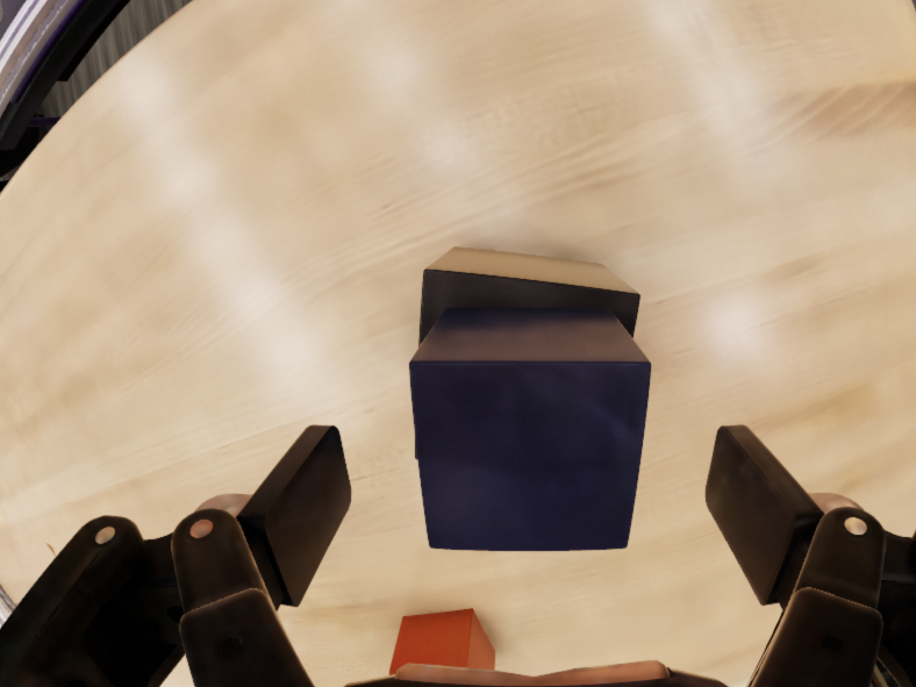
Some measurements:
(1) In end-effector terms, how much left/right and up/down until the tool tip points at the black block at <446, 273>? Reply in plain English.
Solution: The move is 0.024 m to the left and 0.035 m up.
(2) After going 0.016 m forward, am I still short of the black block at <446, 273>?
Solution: yes
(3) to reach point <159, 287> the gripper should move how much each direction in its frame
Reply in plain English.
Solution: 0.197 m to the left, 0.027 m up and 0.103 m forward, relative to the hand.
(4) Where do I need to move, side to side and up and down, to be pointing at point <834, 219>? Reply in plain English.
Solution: Move 0.152 m to the right and 0.059 m up to align with point <834, 219>.
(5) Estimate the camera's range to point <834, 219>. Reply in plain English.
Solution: Roughly 0.193 m from the viewpoint.
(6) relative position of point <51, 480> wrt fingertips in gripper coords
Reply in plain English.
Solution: Head 0.397 m to the left, 0.120 m down and 0.104 m forward.
